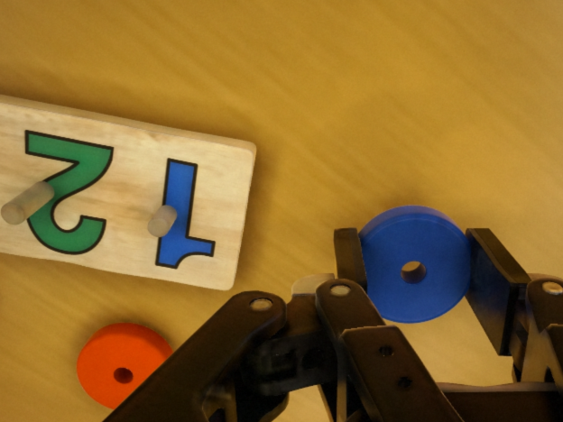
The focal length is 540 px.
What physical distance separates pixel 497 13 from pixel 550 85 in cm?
3.0

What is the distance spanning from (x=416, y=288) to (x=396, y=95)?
0.064 m

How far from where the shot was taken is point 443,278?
160mm

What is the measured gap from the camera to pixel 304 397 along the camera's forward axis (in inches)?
8.81

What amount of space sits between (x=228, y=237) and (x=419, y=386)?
0.109m

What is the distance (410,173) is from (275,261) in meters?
0.059

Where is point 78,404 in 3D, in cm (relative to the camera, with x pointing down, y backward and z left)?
(8.2, -23.1, 8.6)

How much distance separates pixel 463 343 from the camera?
0.690ft

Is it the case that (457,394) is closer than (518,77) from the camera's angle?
Yes

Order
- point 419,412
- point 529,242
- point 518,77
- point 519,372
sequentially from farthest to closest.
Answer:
point 529,242 → point 518,77 → point 519,372 → point 419,412

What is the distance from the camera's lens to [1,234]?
0.188m

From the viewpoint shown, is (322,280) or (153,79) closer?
(322,280)

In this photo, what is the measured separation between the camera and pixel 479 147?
0.595 feet

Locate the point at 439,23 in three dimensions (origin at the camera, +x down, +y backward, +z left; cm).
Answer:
(-5.9, -16.8, -5.0)

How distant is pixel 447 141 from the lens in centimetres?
18.1

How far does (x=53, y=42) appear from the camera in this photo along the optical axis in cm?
17.6

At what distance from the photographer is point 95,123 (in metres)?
0.172
